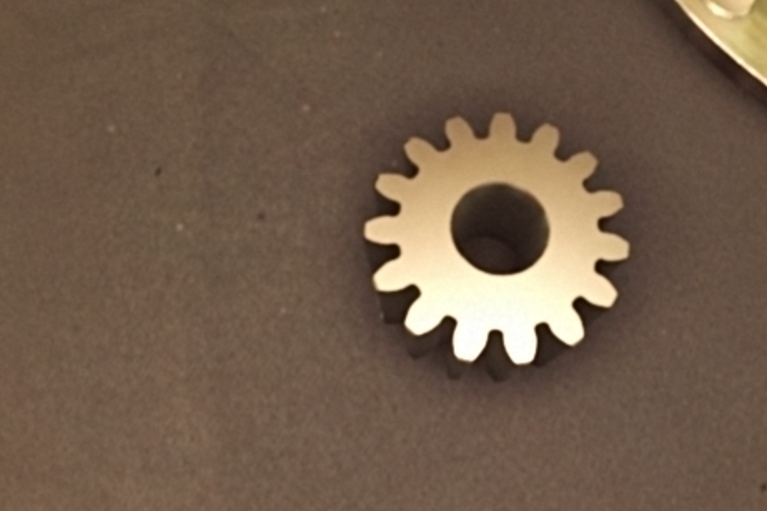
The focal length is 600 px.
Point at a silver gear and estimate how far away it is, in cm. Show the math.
Pixel: (494, 182)
Edges: (427, 141), (562, 353)
Apparent size = √((562 − 427)² + (353 − 141)²) = 251 px
Real size ≈ 4.0 cm
Distance from the camera = focal length × real size ÷ apparent size = 600 × 4.0 ÷ 251 = 9.6 cm
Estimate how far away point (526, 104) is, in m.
0.13
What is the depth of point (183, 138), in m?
0.13
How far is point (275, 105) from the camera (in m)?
0.13
